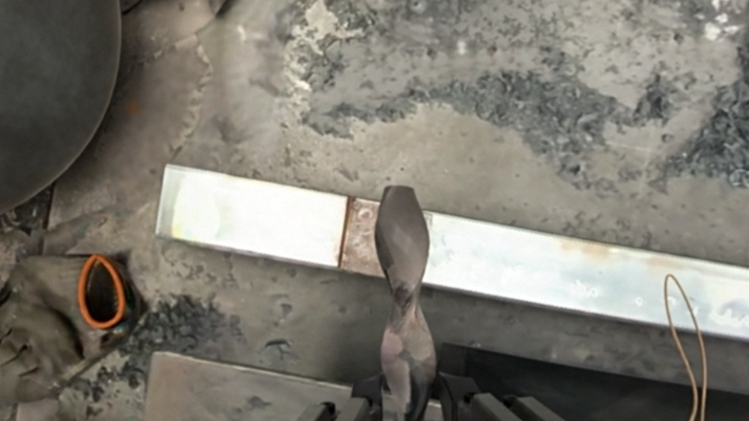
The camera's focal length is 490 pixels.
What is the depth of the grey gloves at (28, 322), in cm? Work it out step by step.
True size ≈ 12.1 cm
Endpoints: (3, 285), (69, 381)
Size in pixels = √((69 - 3)² + (381 - 285)²) = 116 px
Depth = focal length × true size / size in pixels = 490 × 12.1 / 116 = 51.1 cm
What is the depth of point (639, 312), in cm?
47.6
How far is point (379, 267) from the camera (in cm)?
46.3
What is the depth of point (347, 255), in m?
0.46
